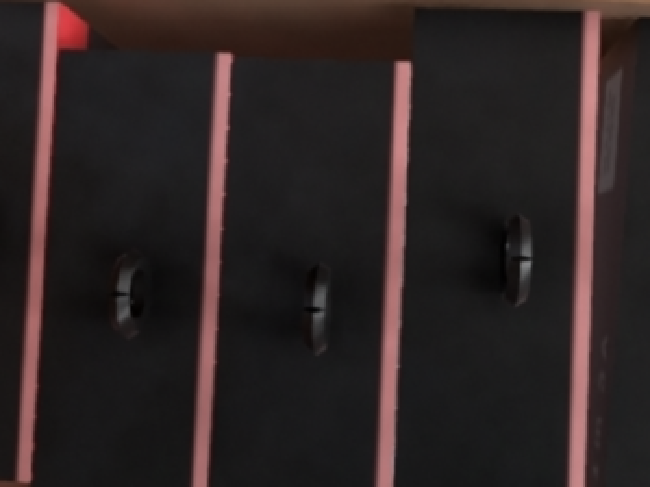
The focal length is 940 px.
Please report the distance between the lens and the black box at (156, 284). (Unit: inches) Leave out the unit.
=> 5.7
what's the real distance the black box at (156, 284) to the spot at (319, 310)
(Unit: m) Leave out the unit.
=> 0.029
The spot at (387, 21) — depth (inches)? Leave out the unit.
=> 6.2
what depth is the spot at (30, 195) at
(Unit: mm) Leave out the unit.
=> 148
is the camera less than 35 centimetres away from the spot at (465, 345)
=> yes
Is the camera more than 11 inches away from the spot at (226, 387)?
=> no
